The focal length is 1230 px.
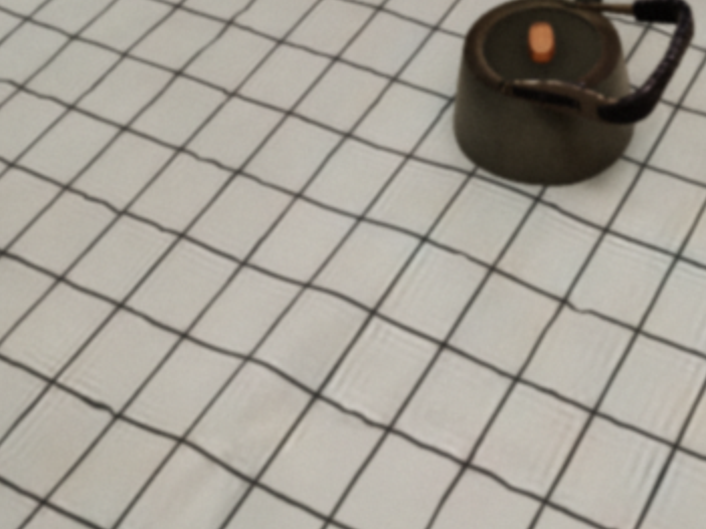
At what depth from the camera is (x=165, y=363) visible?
22.96 inches

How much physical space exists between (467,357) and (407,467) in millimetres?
60

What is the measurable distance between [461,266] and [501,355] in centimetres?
5.2

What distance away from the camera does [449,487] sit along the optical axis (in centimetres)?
52.4

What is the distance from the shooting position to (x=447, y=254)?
1.950 feet

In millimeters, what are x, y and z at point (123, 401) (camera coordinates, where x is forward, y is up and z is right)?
(573, -60, -101)

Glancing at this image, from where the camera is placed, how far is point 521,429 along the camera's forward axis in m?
0.536

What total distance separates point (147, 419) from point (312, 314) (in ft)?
0.280

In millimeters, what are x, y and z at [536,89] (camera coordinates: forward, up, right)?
(570, 82, 86)

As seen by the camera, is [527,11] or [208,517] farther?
[527,11]

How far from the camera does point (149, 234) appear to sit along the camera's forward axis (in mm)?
633

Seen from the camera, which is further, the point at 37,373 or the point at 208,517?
the point at 37,373

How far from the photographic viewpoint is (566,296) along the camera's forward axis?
575mm

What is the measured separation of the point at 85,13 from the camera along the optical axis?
0.750 metres

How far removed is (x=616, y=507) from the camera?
507mm

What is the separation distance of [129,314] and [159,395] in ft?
0.163
